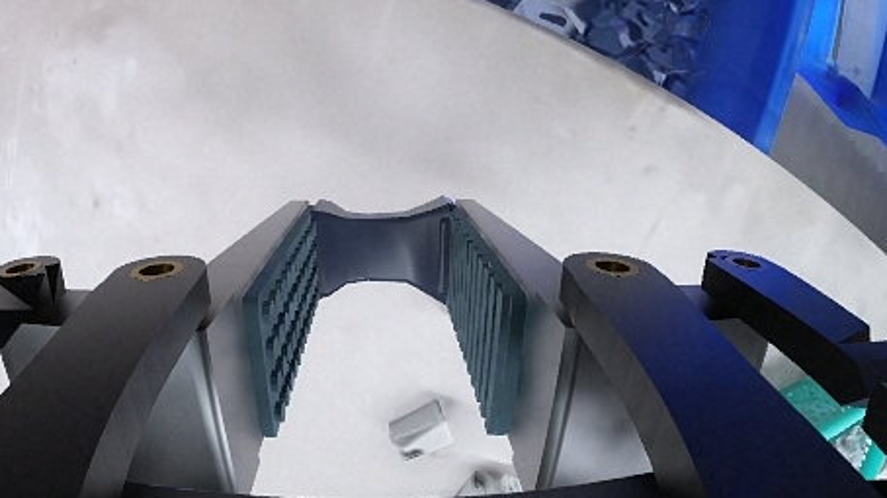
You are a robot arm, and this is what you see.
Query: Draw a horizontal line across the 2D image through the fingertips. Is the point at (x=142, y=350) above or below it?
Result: below
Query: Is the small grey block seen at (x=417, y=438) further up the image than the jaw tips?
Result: no
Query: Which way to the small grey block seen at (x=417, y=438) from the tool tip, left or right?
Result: right
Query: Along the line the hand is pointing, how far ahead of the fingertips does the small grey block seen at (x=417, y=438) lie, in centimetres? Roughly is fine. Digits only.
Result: 3
